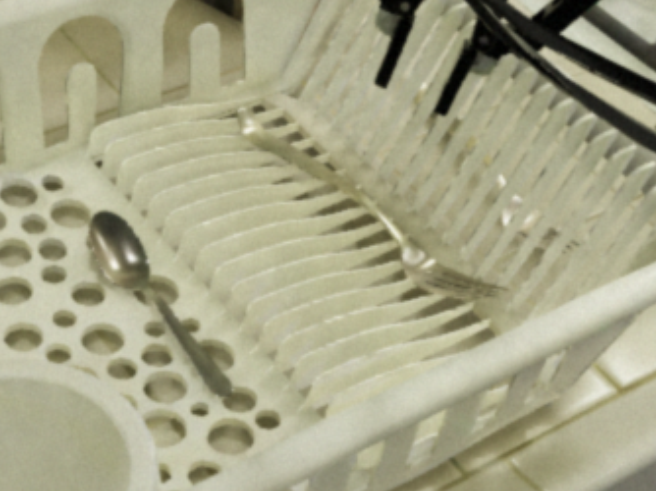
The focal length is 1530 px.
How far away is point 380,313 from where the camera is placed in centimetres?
81.4

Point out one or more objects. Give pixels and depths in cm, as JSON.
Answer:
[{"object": "fork", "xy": [279, 148], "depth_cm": 89.5}, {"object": "spoon", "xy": [116, 238], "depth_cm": 83.1}]

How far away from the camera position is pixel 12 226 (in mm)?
844

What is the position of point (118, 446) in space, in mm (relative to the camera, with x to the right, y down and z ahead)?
(-87, 84, 638)

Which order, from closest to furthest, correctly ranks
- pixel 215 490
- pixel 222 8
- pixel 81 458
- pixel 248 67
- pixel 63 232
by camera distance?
pixel 215 490, pixel 81 458, pixel 63 232, pixel 248 67, pixel 222 8

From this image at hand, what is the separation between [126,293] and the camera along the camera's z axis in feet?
2.68

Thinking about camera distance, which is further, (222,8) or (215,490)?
(222,8)

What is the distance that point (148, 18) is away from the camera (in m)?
0.87

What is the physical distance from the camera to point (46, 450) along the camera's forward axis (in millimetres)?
672

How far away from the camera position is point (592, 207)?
32.16 inches

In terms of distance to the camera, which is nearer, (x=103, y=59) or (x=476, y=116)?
(x=476, y=116)

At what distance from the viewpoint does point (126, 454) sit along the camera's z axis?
0.63m

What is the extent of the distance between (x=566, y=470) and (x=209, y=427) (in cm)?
18.5

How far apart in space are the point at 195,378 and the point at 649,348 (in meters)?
0.26

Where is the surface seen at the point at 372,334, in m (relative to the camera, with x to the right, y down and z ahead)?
(0.023, 0.047, 0.794)

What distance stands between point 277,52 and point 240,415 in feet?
0.89

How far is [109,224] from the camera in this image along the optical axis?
0.83 metres

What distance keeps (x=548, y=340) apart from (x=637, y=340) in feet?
0.59
